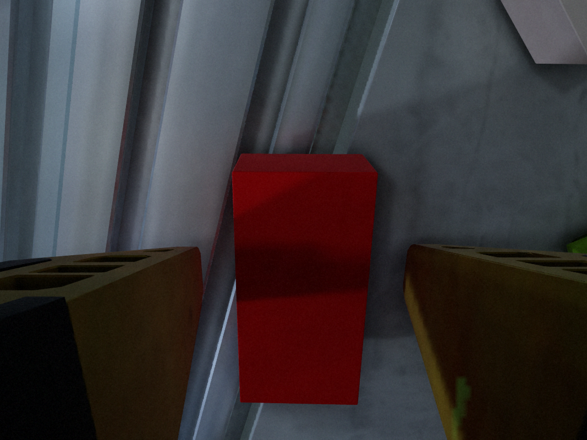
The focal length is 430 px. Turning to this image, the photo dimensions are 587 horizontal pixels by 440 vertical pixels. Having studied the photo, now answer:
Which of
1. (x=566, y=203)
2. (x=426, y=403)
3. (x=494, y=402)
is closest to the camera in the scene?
(x=494, y=402)

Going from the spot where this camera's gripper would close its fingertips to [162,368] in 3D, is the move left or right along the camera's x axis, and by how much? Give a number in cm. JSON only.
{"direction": "left", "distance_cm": 2.4}

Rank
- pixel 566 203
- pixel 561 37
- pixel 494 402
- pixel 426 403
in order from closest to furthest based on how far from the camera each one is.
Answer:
pixel 494 402
pixel 561 37
pixel 566 203
pixel 426 403

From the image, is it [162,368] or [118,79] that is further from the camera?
[118,79]

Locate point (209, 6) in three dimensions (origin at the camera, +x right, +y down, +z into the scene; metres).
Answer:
(-0.020, -0.051, 0.101)

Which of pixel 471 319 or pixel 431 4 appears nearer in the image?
pixel 471 319

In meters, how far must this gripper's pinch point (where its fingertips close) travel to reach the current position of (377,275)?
0.03

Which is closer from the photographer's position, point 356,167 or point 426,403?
point 356,167

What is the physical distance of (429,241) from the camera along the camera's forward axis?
0.12 meters

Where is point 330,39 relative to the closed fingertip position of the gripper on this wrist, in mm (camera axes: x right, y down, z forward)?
(7, -56, 1)

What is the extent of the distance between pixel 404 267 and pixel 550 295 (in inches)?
2.94

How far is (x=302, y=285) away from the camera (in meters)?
0.10

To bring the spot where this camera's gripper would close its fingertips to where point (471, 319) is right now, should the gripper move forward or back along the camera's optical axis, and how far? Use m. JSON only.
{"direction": "back", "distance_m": 0.031}

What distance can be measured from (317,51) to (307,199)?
39mm

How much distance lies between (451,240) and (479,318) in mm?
58

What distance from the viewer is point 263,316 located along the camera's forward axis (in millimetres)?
104

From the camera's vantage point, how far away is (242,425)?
173mm

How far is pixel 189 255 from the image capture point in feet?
0.29

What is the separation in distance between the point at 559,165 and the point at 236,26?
9.3 centimetres

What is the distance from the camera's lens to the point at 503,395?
6.4 centimetres

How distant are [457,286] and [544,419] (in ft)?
0.09

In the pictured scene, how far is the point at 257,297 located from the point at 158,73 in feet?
0.22

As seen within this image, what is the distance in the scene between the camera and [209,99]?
109 mm

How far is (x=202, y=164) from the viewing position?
0.376 ft

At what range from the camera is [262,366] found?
11.0cm

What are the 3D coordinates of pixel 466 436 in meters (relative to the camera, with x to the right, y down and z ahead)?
(0.030, 0.037, 0.075)

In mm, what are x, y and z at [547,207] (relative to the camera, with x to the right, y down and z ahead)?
(71, -4, 123)
